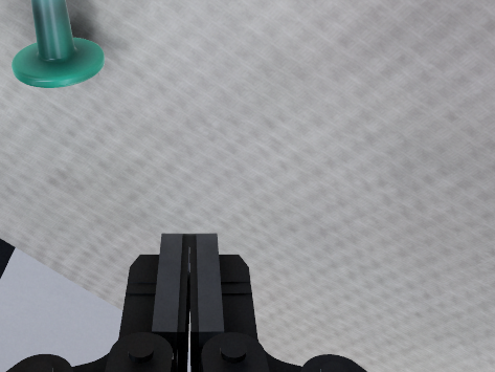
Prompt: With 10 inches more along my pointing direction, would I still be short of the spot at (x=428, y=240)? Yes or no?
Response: No.

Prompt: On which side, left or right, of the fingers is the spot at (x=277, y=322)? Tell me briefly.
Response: I'm going with right.

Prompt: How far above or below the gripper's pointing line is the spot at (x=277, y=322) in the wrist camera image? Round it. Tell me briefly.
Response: Nudge it 7 inches down.

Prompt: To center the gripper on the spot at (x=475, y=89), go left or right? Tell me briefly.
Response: Pretty sure it's right.

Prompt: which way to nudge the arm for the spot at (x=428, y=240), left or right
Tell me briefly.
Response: From what I can see, right.

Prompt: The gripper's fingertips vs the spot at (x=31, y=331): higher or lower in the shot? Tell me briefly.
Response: In the shot, the gripper's fingertips appear higher than the spot at (x=31, y=331).

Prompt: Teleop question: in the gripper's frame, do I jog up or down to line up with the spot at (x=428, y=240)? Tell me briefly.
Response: It's down.

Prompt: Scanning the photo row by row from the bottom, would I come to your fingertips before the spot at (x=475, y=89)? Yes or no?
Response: Yes.

